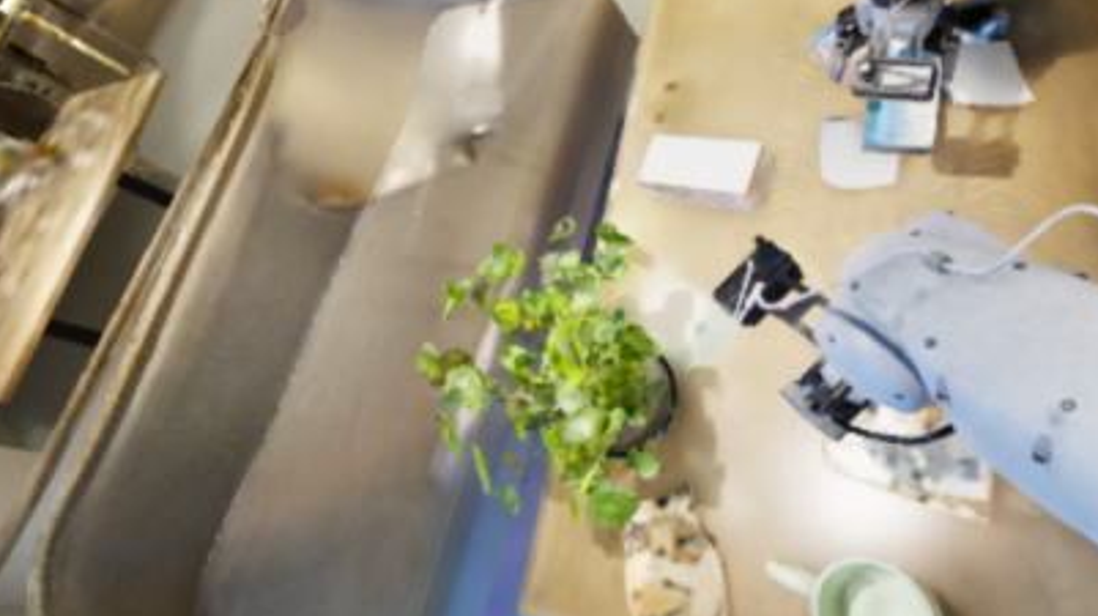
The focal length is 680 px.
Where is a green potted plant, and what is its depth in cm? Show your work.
Location: (617, 412)
Opposite edges: (508, 295), (646, 477)
Size in the image = sqrt((646 - 508)^2 + (477 - 295)^2) = 228 px
True size: about 23.8 cm
Depth = focal length * true size / size in the image = 680 * 23.8 / 228 = 71.0 cm
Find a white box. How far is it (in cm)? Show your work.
Location: (726, 176)
Opposite edges: (644, 163), (766, 178)
Size in the image = sqrt((766 - 644)^2 + (178 - 163)^2) = 123 px
True size: about 16.9 cm
Depth = focal length * true size / size in the image = 680 * 16.9 / 123 = 93.4 cm
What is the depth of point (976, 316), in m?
0.306
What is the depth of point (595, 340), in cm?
73.6
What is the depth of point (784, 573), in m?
0.660
